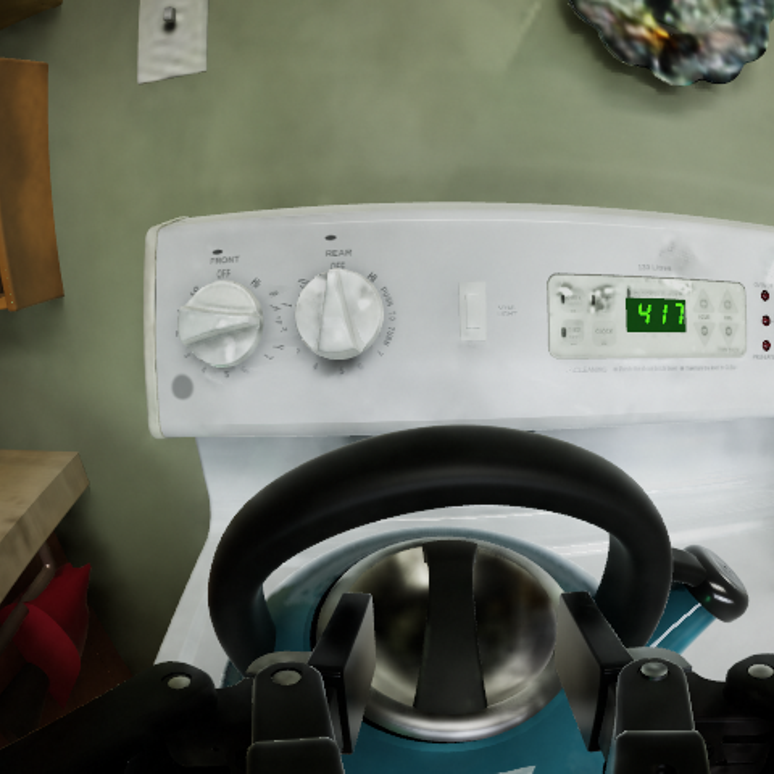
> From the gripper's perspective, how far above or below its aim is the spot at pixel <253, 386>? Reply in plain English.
You need 57 millimeters up.
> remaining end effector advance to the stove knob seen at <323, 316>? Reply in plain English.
About 154 millimeters, forward only.
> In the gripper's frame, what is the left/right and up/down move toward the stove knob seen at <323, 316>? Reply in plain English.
It's 72 millimeters left and 95 millimeters up.
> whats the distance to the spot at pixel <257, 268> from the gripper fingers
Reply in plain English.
About 248 millimeters straight-line.
